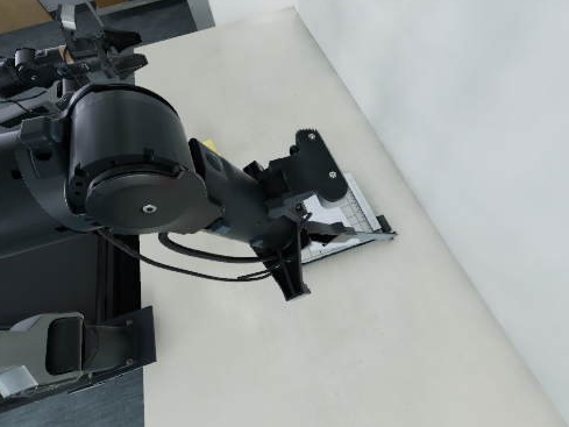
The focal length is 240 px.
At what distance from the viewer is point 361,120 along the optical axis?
718mm

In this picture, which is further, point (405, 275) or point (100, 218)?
point (405, 275)

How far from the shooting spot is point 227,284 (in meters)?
0.535

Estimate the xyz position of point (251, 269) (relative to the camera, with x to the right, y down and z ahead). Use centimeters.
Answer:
(-7.6, 13.0, 54.6)

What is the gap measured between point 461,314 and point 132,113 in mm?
611

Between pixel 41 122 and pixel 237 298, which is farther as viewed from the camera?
pixel 237 298

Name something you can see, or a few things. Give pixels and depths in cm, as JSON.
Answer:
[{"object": "black cutter handle", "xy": [336, 228], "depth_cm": 34.5}]

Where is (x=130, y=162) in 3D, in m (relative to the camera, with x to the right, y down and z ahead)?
(-0.067, -0.022, 0.103)

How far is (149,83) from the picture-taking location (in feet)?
2.884

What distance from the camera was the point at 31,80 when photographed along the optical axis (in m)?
0.518

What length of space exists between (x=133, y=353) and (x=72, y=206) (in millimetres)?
468

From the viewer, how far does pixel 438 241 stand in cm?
54.2

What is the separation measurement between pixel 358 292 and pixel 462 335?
0.202 metres

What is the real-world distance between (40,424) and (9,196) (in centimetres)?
170.5

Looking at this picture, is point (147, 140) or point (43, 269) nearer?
point (147, 140)

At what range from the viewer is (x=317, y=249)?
1.696 ft

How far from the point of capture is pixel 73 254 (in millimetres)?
603

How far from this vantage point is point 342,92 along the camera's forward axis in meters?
0.777
